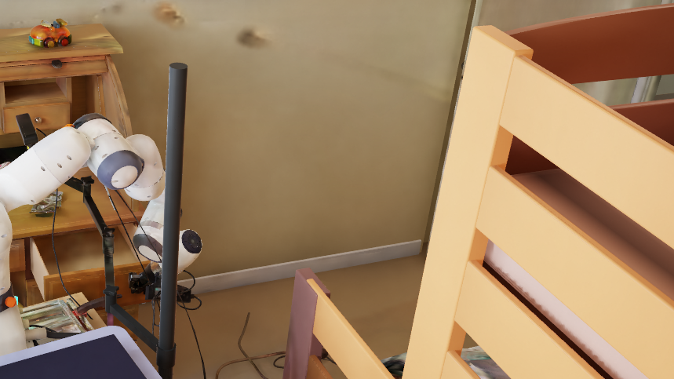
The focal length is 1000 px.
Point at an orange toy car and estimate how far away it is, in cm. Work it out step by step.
Location: (49, 32)
Edge pixels: (29, 36), (69, 31)
Span in the image = √((69 − 29)² + (36 − 31)²) = 40 px
Physical span ≈ 12.6 cm
Depth = focal length × physical span ÷ span in the image = 1000 × 12.6 ÷ 40 = 315.0 cm
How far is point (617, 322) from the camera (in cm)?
151.8
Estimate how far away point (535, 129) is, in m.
1.628
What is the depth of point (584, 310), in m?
1.583
